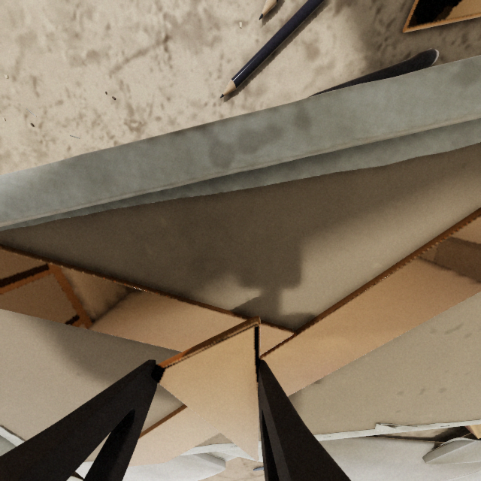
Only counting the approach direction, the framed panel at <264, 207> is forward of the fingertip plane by 1.6 inches.
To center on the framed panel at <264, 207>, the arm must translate right.
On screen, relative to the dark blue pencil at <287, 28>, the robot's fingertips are lower.
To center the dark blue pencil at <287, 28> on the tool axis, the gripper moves 2.0 inches right and 8.4 inches up.
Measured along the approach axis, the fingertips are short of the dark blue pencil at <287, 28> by 3.0 inches.
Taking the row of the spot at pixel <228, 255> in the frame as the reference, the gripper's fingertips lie below it.
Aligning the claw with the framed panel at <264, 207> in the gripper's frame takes 1.2 inches right and 3.0 inches up.
